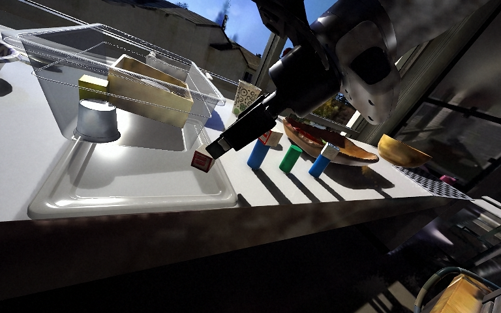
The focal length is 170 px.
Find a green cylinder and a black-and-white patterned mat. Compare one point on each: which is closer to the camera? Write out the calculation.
Green cylinder: pixel (289, 162), depth ~ 38.0 cm
Black-and-white patterned mat: pixel (417, 177), depth ~ 99.5 cm
Depths: 38.0 < 99.5
Answer: green cylinder
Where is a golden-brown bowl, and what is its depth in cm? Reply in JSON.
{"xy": [398, 156], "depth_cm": 110.3}
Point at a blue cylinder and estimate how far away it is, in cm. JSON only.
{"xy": [259, 151], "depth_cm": 33.1}
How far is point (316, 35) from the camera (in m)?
0.169
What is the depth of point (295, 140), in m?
0.608
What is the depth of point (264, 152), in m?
0.333
